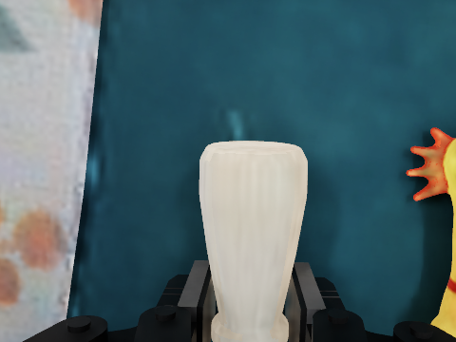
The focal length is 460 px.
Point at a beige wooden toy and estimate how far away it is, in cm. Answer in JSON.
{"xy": [246, 252], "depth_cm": 12.2}
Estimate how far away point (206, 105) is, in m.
0.15
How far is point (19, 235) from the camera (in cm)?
15.7
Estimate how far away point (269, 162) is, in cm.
11.8
